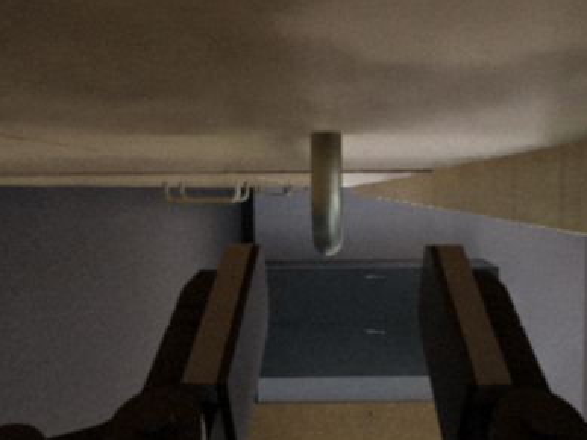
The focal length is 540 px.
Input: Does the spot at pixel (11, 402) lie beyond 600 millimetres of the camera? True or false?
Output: True.
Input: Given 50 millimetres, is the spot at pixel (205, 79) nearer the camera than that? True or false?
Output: False.
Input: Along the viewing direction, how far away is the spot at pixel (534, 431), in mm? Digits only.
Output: 66
